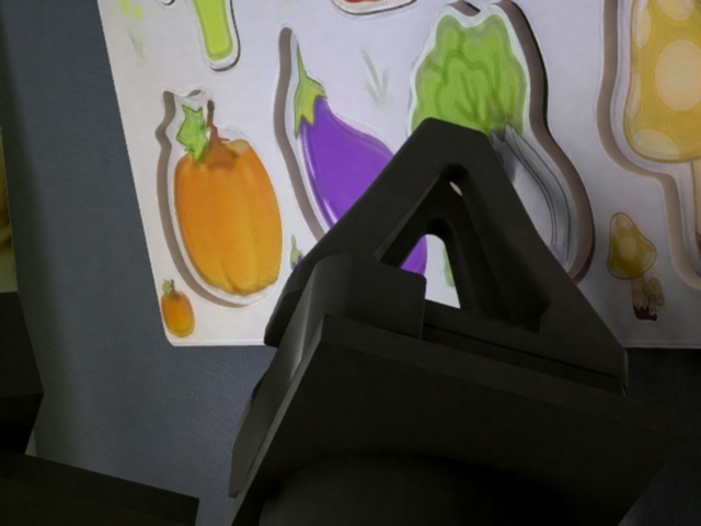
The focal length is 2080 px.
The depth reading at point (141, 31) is sixty centimetres.
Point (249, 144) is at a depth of fifty-seven centimetres.
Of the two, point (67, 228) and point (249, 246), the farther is point (67, 228).
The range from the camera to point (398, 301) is thirty-seven centimetres.
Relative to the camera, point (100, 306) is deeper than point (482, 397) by thirty-four centimetres.
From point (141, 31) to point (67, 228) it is twelve centimetres.
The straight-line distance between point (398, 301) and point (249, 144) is twenty-one centimetres.
